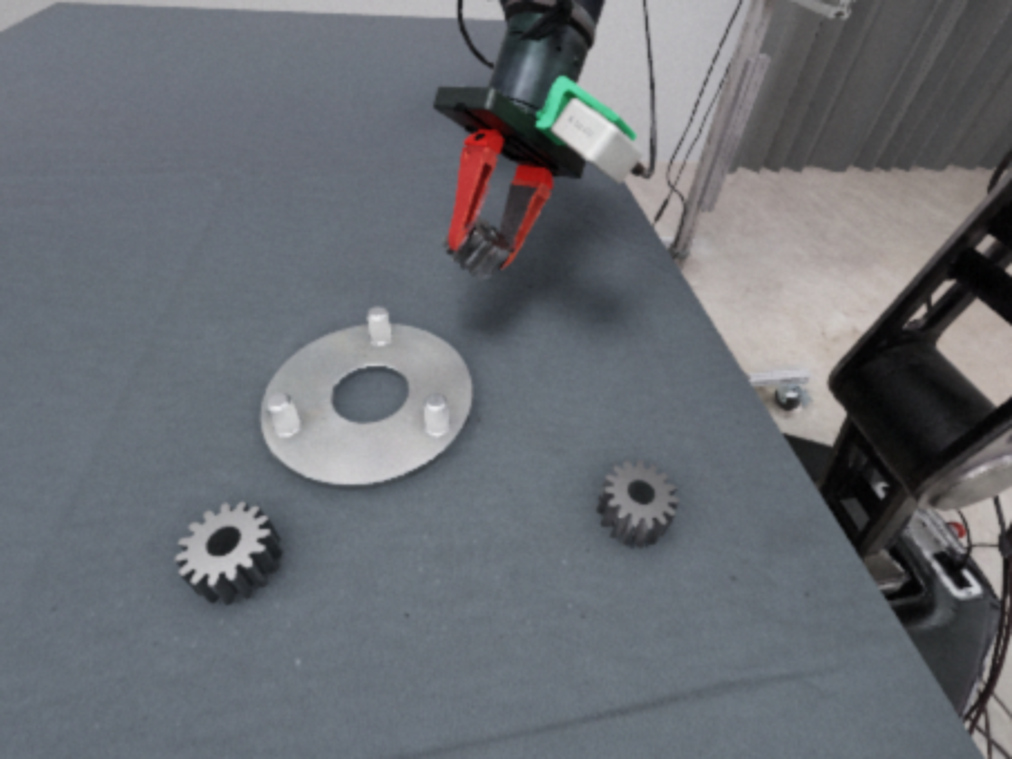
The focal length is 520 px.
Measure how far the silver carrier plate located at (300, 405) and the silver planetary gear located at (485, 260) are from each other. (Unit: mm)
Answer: 155 mm
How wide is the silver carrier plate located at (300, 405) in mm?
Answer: 136 mm
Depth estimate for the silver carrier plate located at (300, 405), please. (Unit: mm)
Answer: 339 mm
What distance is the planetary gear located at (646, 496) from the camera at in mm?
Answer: 303 mm
